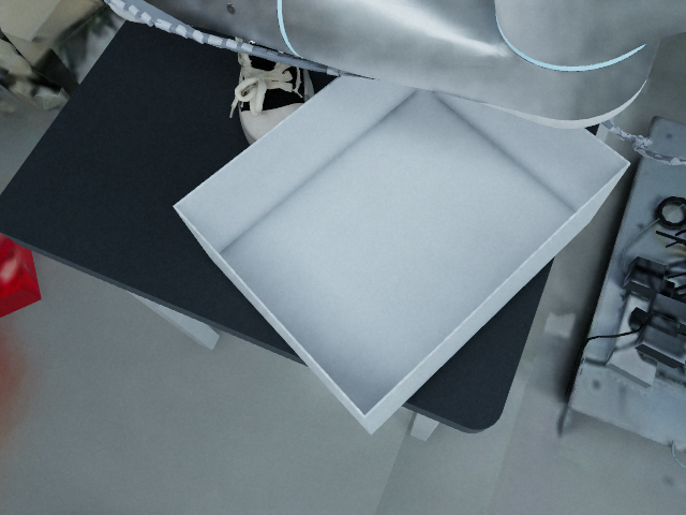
Now determine: point (593, 114) or the white open box at pixel (422, 223), which is farther from the camera?

The white open box at pixel (422, 223).

Now determine: point (516, 101) or point (294, 91), which is farther from the camera?

Point (294, 91).

If I'm looking through this camera, how far away is point (446, 309)?

67.8 cm.

Between the white open box at pixel (422, 223) and point (294, 91), what's the distance?

23.6 cm.

Point (374, 234) is how far from the camera?

72.0 cm.

How far is it from point (446, 309) over to point (503, 315)?

6.6 cm.

Quick check: how far is point (183, 256) from point (374, 234)?

23.9 cm.

Let me know whether point (503, 315) is farther from the camera than 40 cm. (Y/N)

Y.

